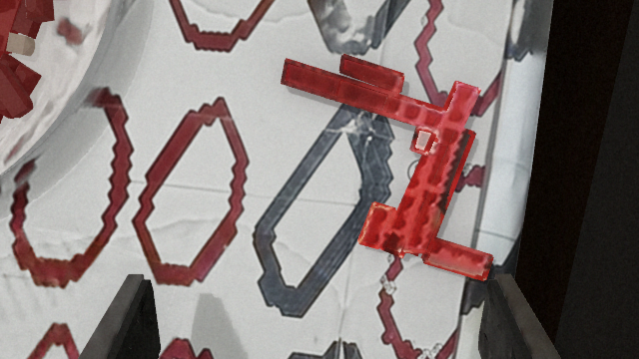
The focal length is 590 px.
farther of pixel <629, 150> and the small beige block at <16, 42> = pixel <629, 150>
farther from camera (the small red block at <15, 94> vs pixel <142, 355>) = small red block at <15, 94>
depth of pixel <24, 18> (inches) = 6.9
